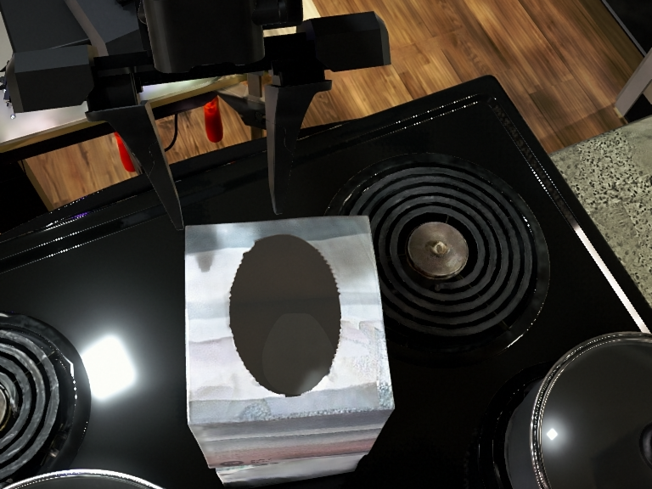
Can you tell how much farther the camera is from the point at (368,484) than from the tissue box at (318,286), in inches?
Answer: approx. 8.2 inches
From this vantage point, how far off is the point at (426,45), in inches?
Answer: approx. 78.6 inches
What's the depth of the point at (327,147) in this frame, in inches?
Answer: approx. 29.8 inches
